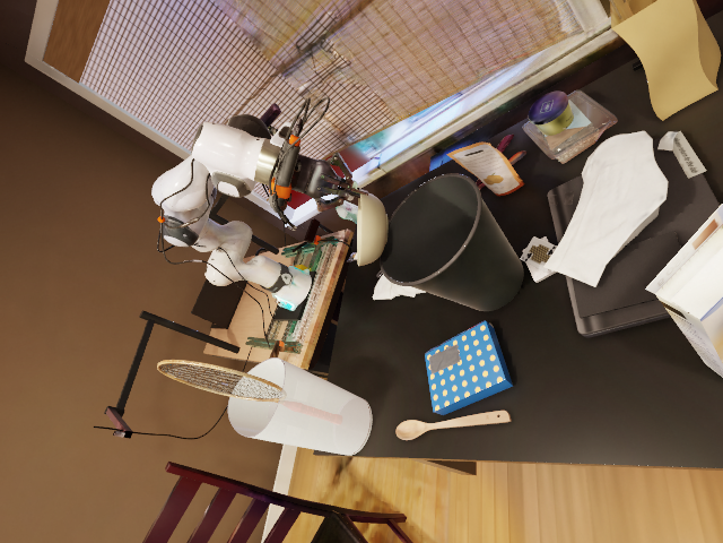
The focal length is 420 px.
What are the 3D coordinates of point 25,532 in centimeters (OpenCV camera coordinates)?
(-133.7, 103.6, 165.4)

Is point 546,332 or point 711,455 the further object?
point 546,332

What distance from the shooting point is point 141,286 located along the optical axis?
2214 mm

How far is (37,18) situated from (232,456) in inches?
89.61

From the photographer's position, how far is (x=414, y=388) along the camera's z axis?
1090 mm

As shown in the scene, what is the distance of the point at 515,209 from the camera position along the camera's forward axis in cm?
110.7

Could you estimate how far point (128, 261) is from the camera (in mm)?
2202

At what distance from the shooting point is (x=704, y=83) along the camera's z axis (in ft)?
2.769

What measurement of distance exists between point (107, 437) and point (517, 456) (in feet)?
6.219

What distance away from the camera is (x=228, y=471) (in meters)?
2.257

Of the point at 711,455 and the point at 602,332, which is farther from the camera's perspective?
the point at 602,332

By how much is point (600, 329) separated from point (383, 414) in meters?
0.589

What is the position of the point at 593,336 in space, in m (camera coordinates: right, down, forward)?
(0.453, 0.127, 0.811)

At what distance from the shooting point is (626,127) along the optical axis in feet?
3.187

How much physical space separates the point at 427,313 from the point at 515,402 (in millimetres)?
367

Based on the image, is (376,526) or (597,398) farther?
(376,526)

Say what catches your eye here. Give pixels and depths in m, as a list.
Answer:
- blue box (486, 373): 0.907 m
- white snack pouch (482, 164): 1.100 m
- brown paper bag (670, 44): 0.777 m
- dark wooden chair (179, 499): 1.320 m
- beige bowl (374, 240): 0.853 m
- black bin (424, 251): 1.066 m

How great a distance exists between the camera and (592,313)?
0.806m
